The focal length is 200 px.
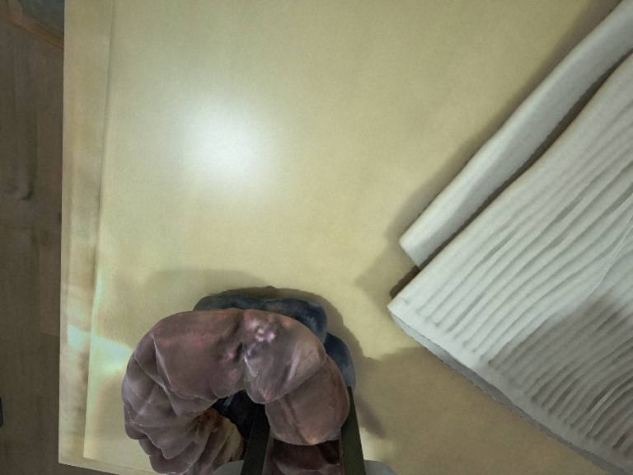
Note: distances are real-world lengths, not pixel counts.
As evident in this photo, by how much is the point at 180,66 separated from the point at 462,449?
0.270 meters

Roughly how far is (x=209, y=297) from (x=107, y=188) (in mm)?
66

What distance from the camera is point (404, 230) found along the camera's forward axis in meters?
0.097

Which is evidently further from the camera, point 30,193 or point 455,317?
point 30,193

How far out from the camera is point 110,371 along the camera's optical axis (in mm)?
120

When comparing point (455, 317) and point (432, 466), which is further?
point (432, 466)

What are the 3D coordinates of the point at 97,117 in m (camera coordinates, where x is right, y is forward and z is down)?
(-0.089, 0.083, -0.049)

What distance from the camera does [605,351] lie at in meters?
0.100

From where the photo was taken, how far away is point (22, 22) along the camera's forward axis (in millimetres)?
334

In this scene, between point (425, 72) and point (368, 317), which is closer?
point (425, 72)

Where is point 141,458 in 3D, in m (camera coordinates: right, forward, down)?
(-0.121, 0.141, 0.153)

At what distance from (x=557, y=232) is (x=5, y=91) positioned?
4.860 ft

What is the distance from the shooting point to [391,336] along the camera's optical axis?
115mm

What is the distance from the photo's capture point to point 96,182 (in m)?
0.090

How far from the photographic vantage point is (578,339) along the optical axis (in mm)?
97

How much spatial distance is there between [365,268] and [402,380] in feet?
0.260

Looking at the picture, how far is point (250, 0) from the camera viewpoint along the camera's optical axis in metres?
0.073
